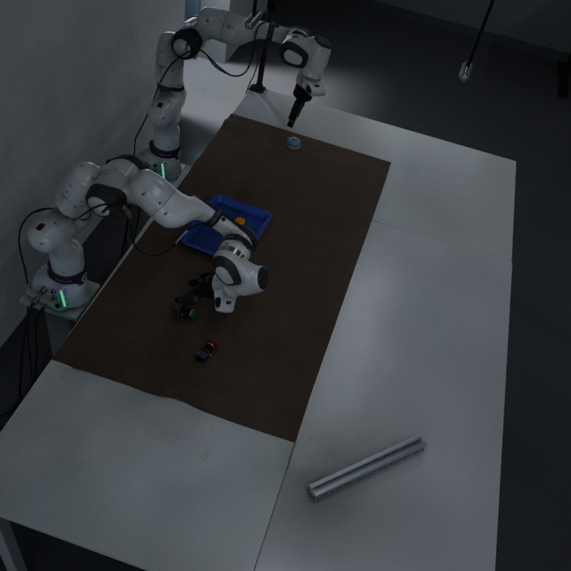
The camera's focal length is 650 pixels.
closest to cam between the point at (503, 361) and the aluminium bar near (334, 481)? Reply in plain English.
Of the point at (503, 361) and the aluminium bar near (334, 481), the shallower in depth is the aluminium bar near (334, 481).
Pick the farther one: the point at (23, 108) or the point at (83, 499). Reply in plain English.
Depth comparison of the point at (23, 108) and the point at (83, 499): the farther is the point at (23, 108).
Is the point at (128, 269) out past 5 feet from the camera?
Yes
